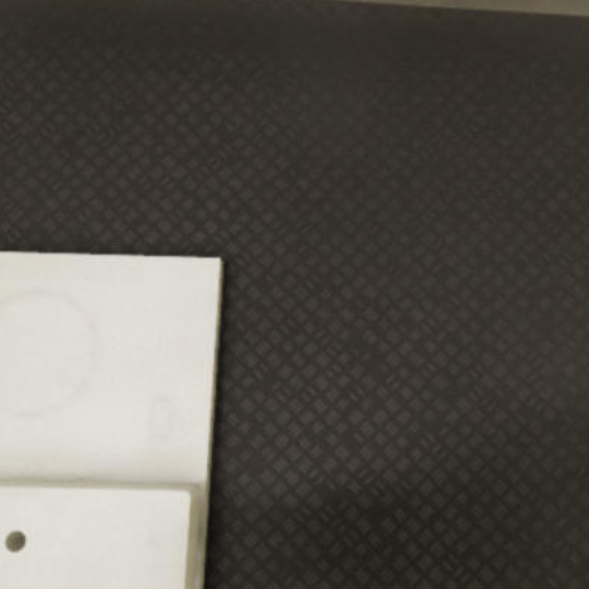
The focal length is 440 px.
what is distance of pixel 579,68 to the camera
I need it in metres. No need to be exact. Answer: Roughly 0.23 meters.
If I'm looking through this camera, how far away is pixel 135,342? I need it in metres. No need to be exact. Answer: It's 0.23 meters away.
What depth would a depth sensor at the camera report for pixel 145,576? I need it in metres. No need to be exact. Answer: Roughly 0.20 meters from the viewpoint.
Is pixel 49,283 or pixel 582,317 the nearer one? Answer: Closer: pixel 582,317
